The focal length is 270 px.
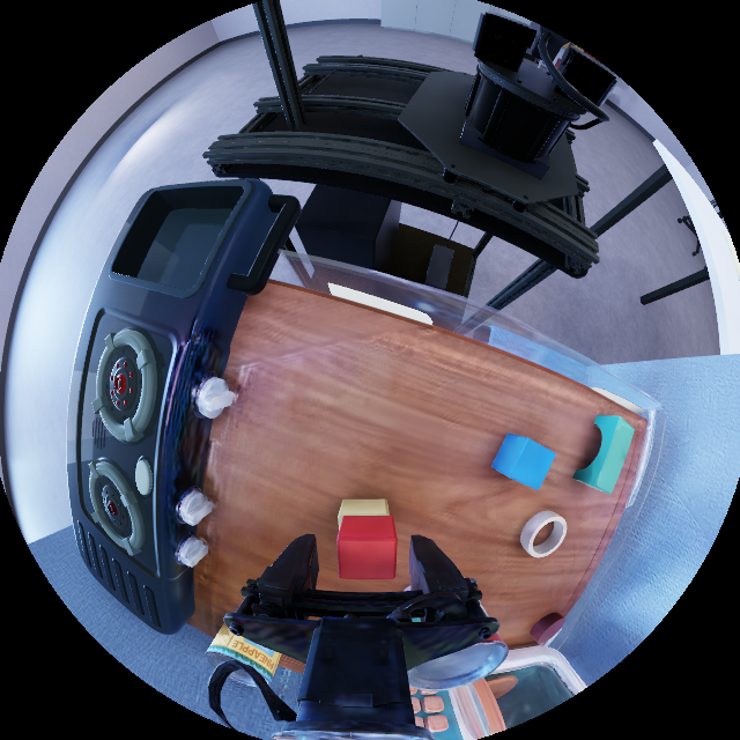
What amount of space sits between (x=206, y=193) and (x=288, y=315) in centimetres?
14.2

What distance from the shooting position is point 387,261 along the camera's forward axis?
0.732 meters

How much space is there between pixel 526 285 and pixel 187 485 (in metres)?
0.470

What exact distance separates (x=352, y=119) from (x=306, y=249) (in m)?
0.304

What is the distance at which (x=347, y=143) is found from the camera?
0.193 metres

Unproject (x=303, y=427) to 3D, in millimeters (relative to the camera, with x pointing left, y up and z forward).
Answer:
(46, -40, 178)

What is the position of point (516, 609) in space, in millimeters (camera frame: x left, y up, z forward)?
(-146, -239, 157)

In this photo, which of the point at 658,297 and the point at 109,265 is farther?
the point at 658,297

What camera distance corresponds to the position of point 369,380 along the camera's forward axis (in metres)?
0.181

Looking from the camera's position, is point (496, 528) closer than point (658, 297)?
Yes

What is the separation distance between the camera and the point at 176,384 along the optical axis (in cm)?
13.9

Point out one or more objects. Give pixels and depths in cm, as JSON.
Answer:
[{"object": "dark blue toy stove", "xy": [178, 335], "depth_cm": 14.2}, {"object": "green arch block", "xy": [606, 467], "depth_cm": 14.1}, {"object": "stove knob", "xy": [214, 393], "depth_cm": 15.8}, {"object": "yellow cube", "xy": [353, 509], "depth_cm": 15.3}, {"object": "blue cube", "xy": [520, 465], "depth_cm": 14.5}, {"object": "red cube", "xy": [361, 537], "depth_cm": 11.6}]

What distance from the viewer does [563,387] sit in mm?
179

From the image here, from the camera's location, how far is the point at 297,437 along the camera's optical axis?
0.177 metres

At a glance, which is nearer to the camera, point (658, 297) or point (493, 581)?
point (493, 581)

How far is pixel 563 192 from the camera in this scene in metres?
0.170

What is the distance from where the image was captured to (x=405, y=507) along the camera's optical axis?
17.2 centimetres

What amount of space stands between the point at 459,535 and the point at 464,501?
0.101 feet
